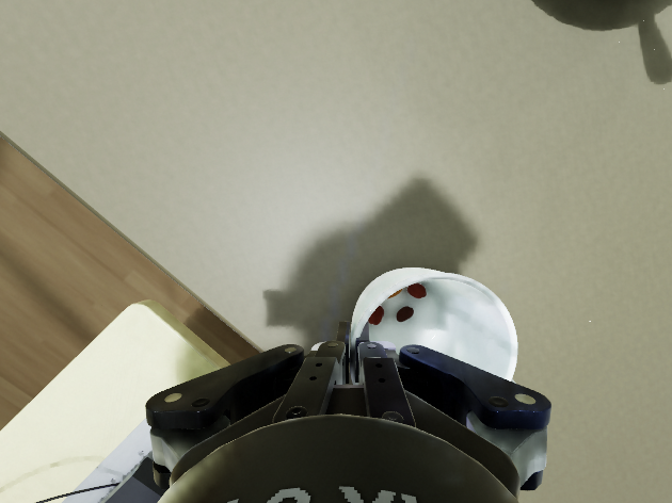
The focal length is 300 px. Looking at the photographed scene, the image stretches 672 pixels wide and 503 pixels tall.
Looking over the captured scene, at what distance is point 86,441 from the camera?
31.5 cm

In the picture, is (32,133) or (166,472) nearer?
(166,472)

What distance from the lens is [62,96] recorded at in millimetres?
216

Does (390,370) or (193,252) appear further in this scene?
(193,252)

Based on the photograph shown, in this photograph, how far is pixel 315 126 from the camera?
21.6 centimetres

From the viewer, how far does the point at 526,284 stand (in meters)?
0.23

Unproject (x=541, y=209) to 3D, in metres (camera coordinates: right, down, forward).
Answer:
(0.160, -0.032, 0.221)

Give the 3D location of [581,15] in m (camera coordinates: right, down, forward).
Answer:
(0.176, -0.167, 0.207)

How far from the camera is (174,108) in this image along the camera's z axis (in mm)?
216

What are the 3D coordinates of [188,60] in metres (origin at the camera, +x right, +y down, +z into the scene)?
(-0.095, -0.125, 0.213)

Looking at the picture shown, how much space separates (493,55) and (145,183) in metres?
0.26

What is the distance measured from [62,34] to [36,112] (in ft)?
0.17

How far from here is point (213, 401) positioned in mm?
95

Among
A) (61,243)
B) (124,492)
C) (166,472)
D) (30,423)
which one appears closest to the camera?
(166,472)

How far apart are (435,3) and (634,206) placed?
0.21 meters

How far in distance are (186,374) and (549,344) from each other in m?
0.34

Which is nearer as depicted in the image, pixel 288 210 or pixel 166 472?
pixel 166 472

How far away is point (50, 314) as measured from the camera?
1.17 metres

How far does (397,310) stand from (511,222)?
113 millimetres

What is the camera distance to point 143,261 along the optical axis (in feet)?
3.77

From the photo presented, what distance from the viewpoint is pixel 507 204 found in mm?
221

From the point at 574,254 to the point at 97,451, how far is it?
487 mm

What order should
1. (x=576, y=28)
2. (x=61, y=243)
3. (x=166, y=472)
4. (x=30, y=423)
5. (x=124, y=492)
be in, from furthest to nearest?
(x=61, y=243) → (x=30, y=423) → (x=124, y=492) → (x=576, y=28) → (x=166, y=472)
